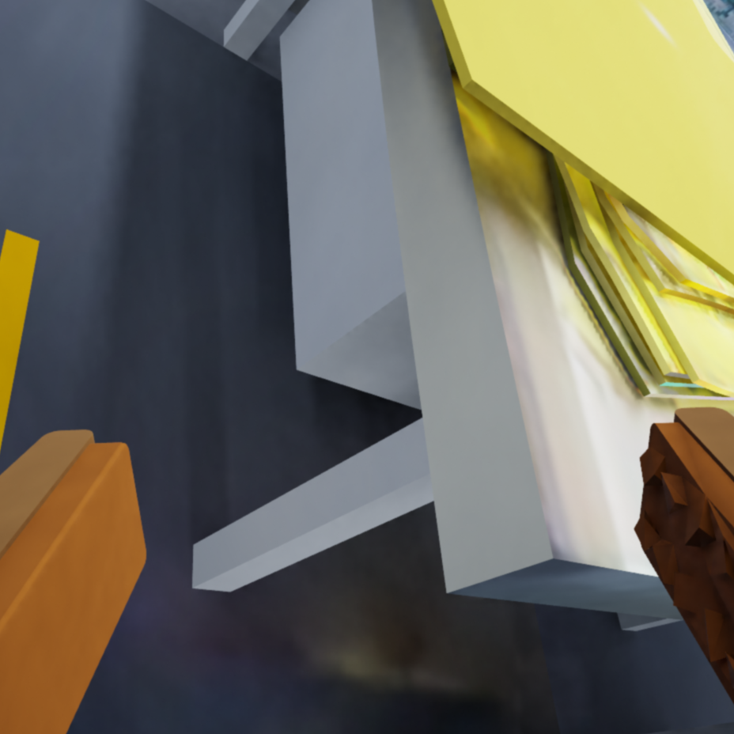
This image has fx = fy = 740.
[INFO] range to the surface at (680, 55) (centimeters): 48.5
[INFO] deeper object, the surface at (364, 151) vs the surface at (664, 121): surface at (364, 151)
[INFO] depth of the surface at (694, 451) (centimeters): 5.7
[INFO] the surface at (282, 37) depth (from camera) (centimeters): 158.1
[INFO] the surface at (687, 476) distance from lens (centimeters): 5.5
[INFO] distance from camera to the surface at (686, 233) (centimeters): 30.3
